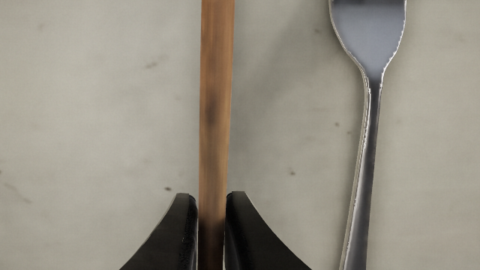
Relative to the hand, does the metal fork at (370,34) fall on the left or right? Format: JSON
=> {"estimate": "right"}
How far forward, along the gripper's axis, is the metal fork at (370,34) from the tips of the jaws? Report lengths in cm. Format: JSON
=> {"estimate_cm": 2.9}
